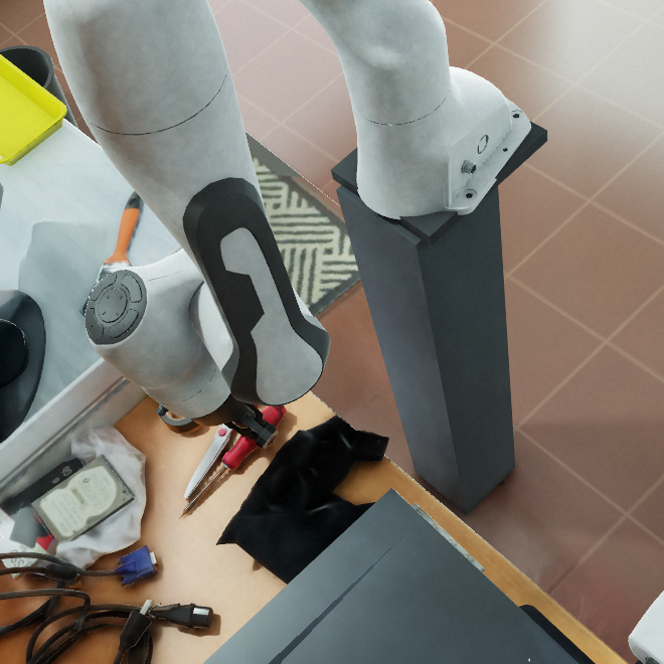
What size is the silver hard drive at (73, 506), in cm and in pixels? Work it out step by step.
Real span ≈ 9.8 cm
Edges: (46, 526), (117, 477)
Span in pixels = sqrt((117 - 46)^2 + (526 - 477)^2) = 86 px
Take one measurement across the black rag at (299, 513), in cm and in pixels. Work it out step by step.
Real span ≈ 19.3 cm
Edges: (263, 566), (358, 430)
Span in pixels = sqrt((358 - 263)^2 + (566 - 430)^2) = 166 px
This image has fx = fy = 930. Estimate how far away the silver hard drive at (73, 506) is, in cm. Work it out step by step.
Distance from the camera = focal length * real span / span in pixels = 930 * 9.8 / 86 = 106.0 cm
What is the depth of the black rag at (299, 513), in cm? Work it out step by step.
Distance from the camera = focal length * real span / span in pixels = 930 * 19.3 / 166 = 108.1 cm
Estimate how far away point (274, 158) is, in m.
2.444
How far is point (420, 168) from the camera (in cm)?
103.7
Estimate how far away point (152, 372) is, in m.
0.839
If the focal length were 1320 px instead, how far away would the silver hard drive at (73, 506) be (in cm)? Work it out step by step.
Distance from the camera = focal length * real span / span in pixels = 1320 * 9.8 / 86 = 150.4 cm
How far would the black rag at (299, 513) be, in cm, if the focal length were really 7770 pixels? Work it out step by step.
Distance from the camera = focal length * real span / span in pixels = 7770 * 19.3 / 166 = 903.4 cm
